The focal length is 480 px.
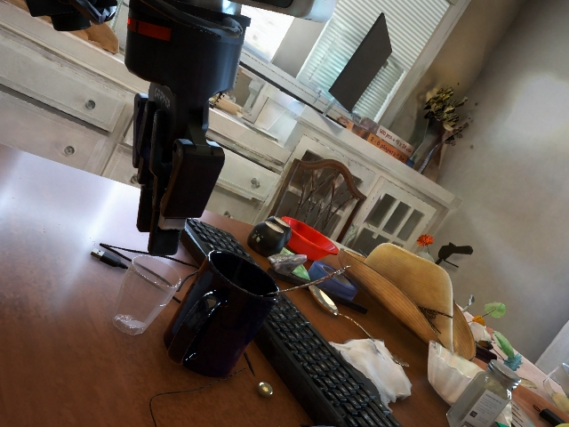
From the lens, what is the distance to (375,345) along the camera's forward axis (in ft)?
2.393

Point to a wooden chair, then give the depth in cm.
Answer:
(347, 226), 228.0 cm

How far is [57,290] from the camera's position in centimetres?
45.7

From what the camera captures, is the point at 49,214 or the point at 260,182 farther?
the point at 260,182

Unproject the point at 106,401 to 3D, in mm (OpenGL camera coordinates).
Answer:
(-136, -143, -366)

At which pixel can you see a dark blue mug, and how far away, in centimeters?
[202,347], 44.9 centimeters

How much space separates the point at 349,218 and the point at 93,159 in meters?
1.156

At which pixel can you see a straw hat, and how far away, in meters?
(418, 304), 0.887 meters

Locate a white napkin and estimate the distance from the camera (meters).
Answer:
(356, 356), 0.641 meters

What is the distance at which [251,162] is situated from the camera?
2.029m

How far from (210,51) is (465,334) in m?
0.851

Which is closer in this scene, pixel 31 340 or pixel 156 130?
pixel 156 130

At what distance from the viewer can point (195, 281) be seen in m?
0.463

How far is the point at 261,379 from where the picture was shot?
51.0cm

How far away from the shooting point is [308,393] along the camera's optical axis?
1.632ft

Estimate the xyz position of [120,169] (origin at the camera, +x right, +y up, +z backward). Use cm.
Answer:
(-63.9, 17.2, -187.1)

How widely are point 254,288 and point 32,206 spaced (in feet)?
0.960

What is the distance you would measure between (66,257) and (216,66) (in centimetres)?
32.2

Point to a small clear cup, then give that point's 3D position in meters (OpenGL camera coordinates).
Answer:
[129,312], at (-0.143, -0.092, -0.444)

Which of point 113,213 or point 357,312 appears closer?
point 113,213

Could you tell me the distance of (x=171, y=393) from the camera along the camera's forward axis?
1.356 feet

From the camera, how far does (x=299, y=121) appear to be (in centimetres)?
210.1
